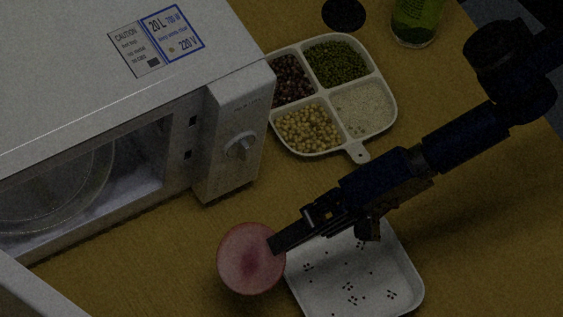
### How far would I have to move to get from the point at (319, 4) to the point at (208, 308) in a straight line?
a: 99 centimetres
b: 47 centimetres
b

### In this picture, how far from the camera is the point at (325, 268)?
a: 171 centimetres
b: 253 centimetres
b

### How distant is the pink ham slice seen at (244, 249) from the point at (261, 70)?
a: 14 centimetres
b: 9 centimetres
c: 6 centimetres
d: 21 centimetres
d

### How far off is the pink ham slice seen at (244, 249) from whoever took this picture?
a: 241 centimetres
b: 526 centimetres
a

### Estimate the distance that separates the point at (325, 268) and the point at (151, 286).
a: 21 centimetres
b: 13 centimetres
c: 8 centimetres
a

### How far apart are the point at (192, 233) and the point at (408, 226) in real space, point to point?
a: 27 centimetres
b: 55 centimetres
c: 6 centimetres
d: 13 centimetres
a

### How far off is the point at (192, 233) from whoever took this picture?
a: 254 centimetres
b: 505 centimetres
a

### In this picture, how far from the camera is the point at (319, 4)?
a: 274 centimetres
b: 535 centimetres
a

